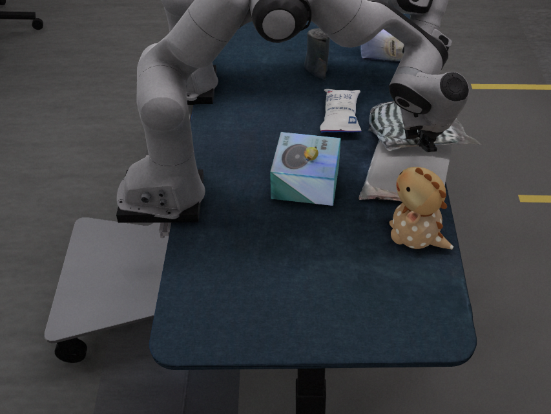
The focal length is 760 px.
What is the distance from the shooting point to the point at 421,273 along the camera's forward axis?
1778 millimetres

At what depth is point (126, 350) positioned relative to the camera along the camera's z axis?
2.540m

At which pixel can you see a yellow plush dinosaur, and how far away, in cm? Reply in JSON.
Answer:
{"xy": [416, 183], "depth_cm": 174.6}

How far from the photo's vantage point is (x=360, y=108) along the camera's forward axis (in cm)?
224.4

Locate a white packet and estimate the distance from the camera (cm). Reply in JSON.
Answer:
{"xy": [344, 100], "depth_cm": 220.2}

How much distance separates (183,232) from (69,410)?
85.9 cm

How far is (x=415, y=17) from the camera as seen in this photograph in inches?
83.31

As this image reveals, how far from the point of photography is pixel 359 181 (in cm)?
201.5

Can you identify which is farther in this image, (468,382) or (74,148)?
(74,148)

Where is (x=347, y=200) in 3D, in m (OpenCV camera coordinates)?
(0.186, -0.016, 1.962)

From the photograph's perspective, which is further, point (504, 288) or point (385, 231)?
point (504, 288)

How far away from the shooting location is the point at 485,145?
3264 mm

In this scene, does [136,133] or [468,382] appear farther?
[136,133]

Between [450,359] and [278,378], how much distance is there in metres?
0.941

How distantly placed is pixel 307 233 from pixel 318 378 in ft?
1.222

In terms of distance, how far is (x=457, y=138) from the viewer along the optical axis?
2031 mm

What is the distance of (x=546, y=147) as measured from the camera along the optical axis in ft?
10.653

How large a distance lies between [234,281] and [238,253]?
8.8 cm

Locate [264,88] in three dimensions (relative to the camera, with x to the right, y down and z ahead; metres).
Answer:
(-0.034, -0.362, 2.326)
